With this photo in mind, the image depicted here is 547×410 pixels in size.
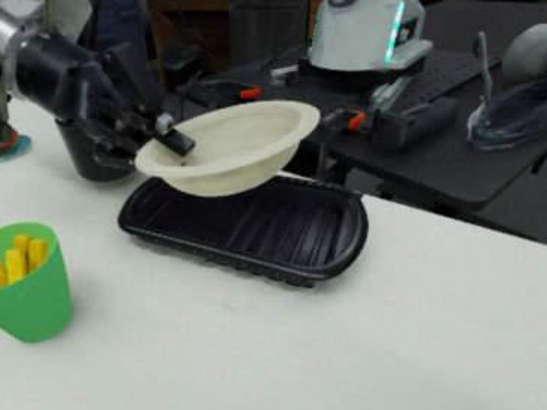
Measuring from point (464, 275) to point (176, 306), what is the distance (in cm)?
25.7

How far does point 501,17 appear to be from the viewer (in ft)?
3.87

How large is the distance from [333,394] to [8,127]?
1.153ft

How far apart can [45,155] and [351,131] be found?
0.49 meters

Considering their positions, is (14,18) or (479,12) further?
(479,12)

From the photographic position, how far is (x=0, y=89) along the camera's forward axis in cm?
28.1

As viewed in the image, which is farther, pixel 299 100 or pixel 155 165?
pixel 299 100

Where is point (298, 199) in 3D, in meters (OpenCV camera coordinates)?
(0.022, -0.004, 0.423)

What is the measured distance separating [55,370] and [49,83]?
248mm

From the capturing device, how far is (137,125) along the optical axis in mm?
310

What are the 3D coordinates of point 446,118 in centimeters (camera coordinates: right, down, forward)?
(22.5, -11.6, 54.6)

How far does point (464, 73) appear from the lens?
728 millimetres

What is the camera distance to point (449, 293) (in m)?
0.33

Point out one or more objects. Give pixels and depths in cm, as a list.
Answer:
- cream oval dish (232, 137): 36.4 cm
- black baking tray (317, 232): 38.4 cm
- green cup (34, 300): 22.1 cm

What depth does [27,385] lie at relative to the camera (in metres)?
0.22

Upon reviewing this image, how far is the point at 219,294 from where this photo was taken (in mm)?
308

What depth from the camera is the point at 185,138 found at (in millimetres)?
324

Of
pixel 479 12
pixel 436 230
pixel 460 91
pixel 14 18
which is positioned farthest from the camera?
pixel 479 12
